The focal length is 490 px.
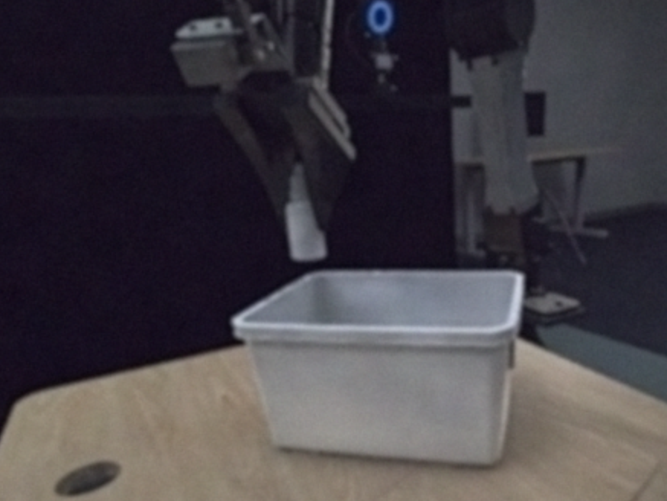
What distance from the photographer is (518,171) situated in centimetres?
67.0

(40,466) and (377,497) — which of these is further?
(40,466)

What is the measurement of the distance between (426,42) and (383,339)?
5.861ft

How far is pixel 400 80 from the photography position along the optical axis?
74.87 inches

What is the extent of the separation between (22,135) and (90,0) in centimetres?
38.9

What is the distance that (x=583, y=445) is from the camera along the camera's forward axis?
36.9 cm

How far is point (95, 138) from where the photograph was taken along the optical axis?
1.557 metres

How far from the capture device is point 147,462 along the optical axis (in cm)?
45.6

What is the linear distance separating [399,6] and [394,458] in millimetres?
1769

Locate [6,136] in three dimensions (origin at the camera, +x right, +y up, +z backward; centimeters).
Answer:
(-76.5, 23.0, -148.5)

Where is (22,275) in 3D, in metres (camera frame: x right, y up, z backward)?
(-0.795, -0.113, -1.505)

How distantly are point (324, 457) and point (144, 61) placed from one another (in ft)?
4.716

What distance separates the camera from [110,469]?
470mm

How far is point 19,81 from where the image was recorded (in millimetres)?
1482

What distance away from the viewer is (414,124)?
1938mm

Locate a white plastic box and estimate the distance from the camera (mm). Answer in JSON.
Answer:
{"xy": [437, 345], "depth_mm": 351}
